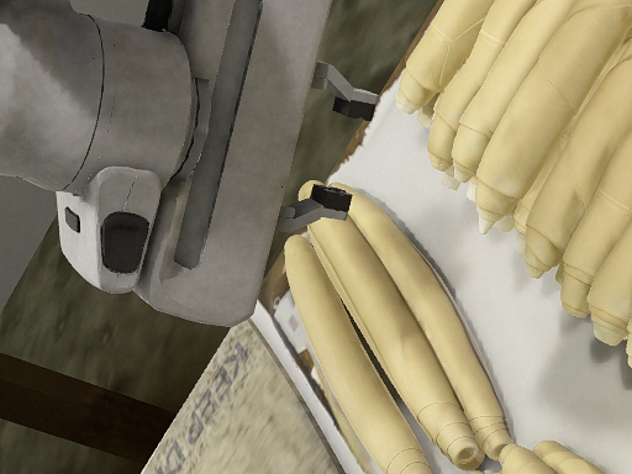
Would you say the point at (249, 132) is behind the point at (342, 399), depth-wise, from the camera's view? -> No
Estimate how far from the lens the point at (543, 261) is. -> About 81.2 cm
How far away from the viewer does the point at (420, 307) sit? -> About 95.0 cm
